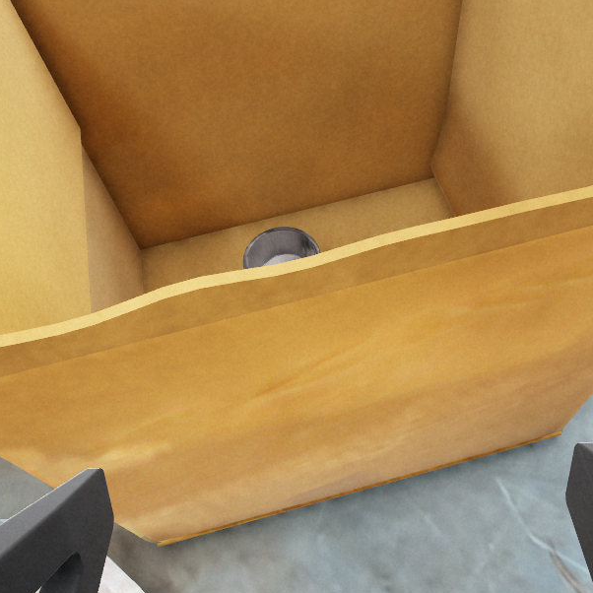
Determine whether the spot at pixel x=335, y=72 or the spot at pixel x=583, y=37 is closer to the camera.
The spot at pixel x=583, y=37

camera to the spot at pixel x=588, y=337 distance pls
8.6 inches

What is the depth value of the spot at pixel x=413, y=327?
6.8 inches

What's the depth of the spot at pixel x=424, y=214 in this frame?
17.9 inches

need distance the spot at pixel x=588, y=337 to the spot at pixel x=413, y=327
3.6 inches

